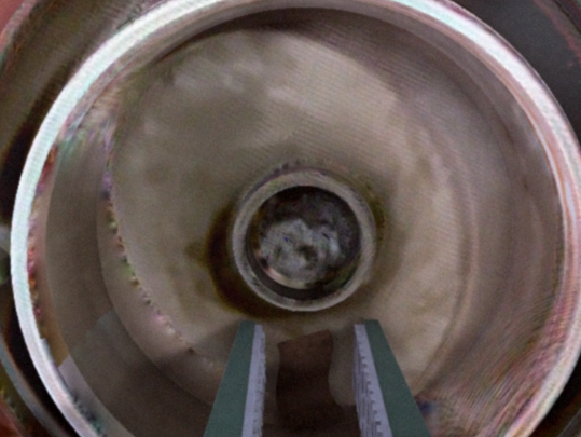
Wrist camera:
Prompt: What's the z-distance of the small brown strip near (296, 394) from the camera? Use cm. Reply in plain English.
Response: From the lens, the small brown strip near (296, 394) is about 19.4 cm away.

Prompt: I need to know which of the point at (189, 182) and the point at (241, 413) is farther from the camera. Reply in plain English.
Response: Of the point at (189, 182) and the point at (241, 413), the one sitting further away is the point at (189, 182).

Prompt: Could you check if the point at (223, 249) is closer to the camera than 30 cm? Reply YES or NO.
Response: YES

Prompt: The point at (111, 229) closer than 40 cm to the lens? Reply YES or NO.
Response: YES

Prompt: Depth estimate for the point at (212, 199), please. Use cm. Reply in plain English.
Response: In camera coordinates, the point at (212, 199) has a depth of 18.4 cm.

